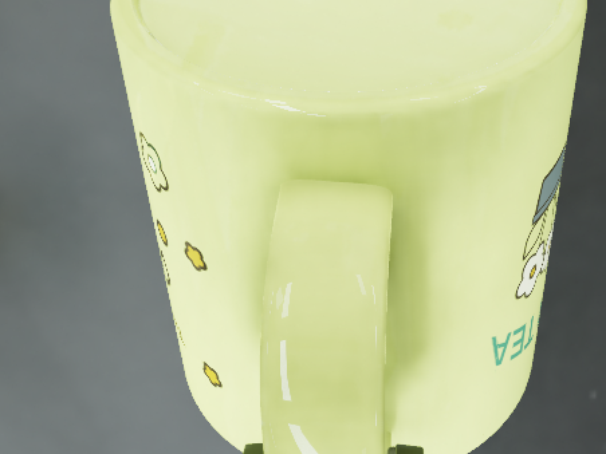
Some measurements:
What is the distance between the camera and the spot at pixel (22, 344), in millimeters?
315
Give the depth of the spot at pixel (6, 407) relative to the camera. Measure in millimeters.
321
What's the as-the-crow-flies distance from the spot at pixel (251, 181) to the spot at pixel (101, 113), in millimeters?
169
How far from the camera would you say the spot at pixel (373, 243) is, in millimeters?
126
From the camera, how far is the spot at pixel (251, 181), in millimeters?
139
Camera-wise, the spot at pixel (223, 4) or the spot at pixel (101, 113), which is closer?
spot at pixel (223, 4)
